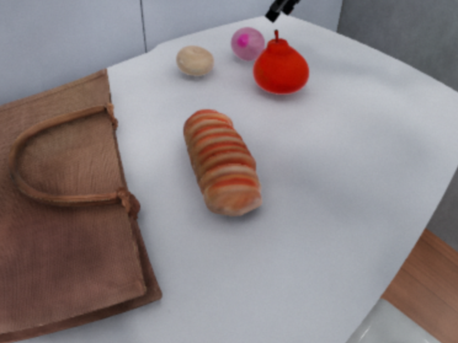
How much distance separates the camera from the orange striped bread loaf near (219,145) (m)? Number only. 0.307
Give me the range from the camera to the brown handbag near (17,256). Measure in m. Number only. 0.231
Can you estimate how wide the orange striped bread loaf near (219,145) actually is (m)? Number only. 0.061
